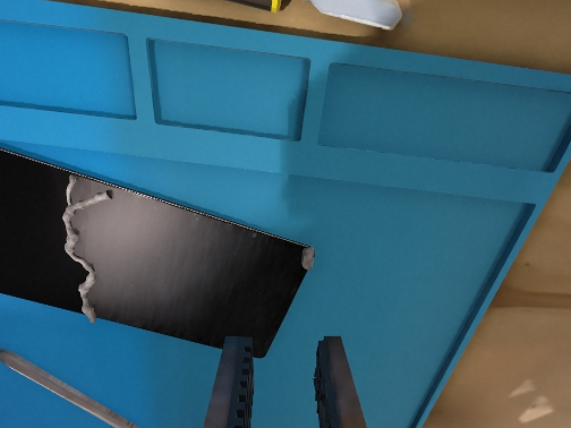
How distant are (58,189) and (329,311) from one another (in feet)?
0.447

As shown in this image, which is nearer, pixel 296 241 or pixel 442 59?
pixel 442 59

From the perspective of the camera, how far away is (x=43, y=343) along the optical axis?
0.513ft

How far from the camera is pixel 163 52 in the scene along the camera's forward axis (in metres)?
0.099

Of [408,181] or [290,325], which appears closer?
[408,181]

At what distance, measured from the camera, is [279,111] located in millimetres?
108

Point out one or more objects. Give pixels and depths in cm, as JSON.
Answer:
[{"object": "silver scalpel", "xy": [31, 371], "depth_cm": 16.3}, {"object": "black phone screen", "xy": [60, 256], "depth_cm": 13.0}]

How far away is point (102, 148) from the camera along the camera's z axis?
10.9 centimetres

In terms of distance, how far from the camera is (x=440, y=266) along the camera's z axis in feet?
0.452

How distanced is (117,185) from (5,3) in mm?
65

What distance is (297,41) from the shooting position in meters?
0.096

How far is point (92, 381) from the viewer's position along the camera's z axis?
0.170 metres

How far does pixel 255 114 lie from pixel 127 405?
0.197 meters

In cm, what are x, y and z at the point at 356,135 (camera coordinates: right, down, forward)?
(2.8, -3.1, 11.2)

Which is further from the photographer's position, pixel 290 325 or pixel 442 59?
pixel 290 325

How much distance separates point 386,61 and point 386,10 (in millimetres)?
15

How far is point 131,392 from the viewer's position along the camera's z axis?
0.174m

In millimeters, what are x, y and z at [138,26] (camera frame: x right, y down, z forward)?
(-48, -62, 93)
